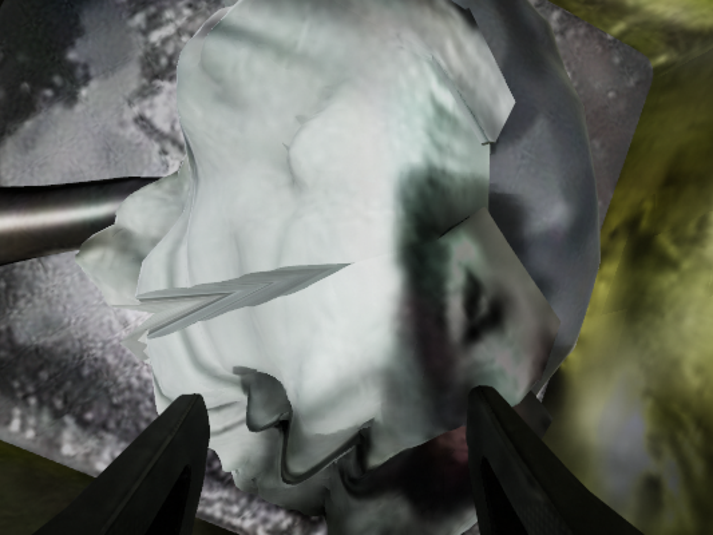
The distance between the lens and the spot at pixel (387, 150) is 11.3 cm.
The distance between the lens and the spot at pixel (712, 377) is 14.7 cm.
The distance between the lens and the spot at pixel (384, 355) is 10.9 cm.
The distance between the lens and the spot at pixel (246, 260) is 10.9 cm.
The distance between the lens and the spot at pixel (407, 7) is 11.7 cm.
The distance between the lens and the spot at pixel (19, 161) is 21.5 cm.
